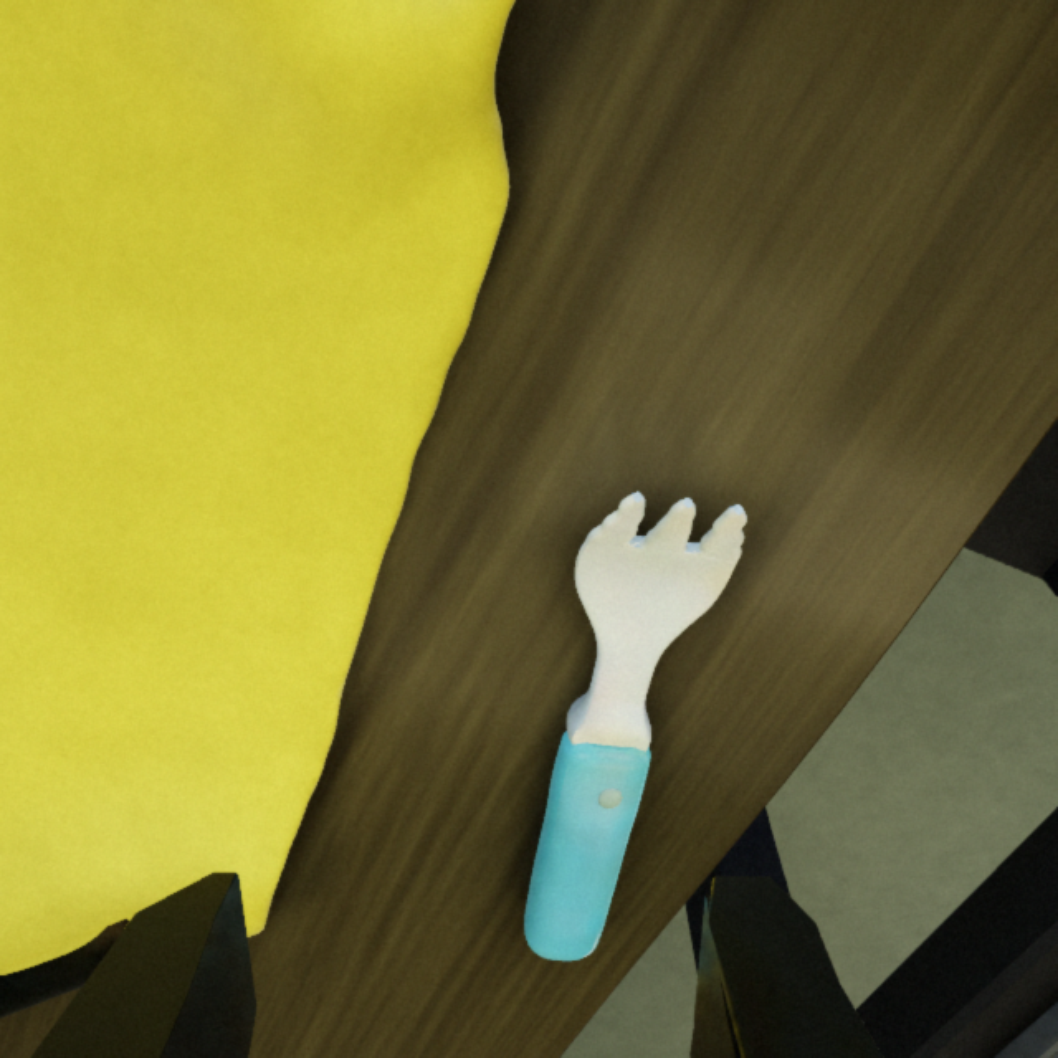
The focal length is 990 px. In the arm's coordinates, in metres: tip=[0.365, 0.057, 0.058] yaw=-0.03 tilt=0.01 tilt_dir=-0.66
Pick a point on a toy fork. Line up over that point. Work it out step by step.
Toy fork: pixel (569, 860)
Going straight down, the gripper lands at: (480, 675)
Offset right in the picture ≈ 0.015 m
Offset up in the picture ≈ -0.031 m
Picture right, in the arm's axes = (cos(yaw), sin(yaw)) = (cos(-0.03), sin(-0.03)) = (1.000, -0.030)
Picture up, in the arm's axes = (-sin(yaw), cos(yaw)) = (0.030, 1.000)
Move = offset right × picture right + offset up × picture up = 0.015 × (1.000, -0.030) + (-0.031) × (0.030, 1.000) = (0.014, -0.031) m
New position = tip + move = (0.365, 0.057) + (0.014, -0.031) = (0.379, 0.026) m
Length of the move = √(0.014² + (-0.031)²) = 0.034 m
Lined up before the move (within 0.02 m)? 0.034 ≥ 0.02, so no
